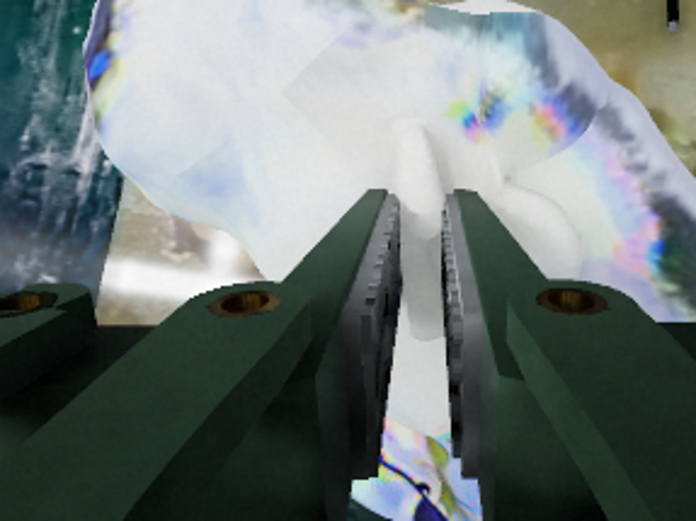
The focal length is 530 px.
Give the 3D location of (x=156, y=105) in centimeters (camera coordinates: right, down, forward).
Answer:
(-4.2, -3.5, 12.7)

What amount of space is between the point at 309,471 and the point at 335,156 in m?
0.09

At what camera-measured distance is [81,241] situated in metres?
0.35

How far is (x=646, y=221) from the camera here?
0.10 meters

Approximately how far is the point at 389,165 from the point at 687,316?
7.6cm

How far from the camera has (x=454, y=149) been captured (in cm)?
11.6

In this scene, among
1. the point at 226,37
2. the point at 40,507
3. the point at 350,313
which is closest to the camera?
the point at 40,507

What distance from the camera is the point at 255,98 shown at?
0.415 ft

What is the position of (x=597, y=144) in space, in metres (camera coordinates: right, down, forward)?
(0.049, -0.023, 0.099)

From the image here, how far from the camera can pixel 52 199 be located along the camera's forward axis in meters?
0.35

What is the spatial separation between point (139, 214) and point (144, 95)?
22.8cm

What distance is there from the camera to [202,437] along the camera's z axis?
0.03 metres

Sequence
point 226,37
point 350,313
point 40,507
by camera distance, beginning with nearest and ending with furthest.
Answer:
point 40,507, point 350,313, point 226,37

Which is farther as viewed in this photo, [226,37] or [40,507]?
[226,37]

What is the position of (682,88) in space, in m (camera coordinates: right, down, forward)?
(0.202, -0.104, 0.296)

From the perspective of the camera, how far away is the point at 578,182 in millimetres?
103

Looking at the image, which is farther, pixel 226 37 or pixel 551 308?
pixel 226 37

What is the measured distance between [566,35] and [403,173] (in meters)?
0.04

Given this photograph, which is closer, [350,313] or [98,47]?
[350,313]

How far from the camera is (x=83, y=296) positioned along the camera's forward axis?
0.05 metres

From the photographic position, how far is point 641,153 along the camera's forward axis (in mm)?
98

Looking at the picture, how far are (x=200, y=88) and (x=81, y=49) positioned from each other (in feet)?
0.93

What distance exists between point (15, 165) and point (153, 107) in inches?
11.04
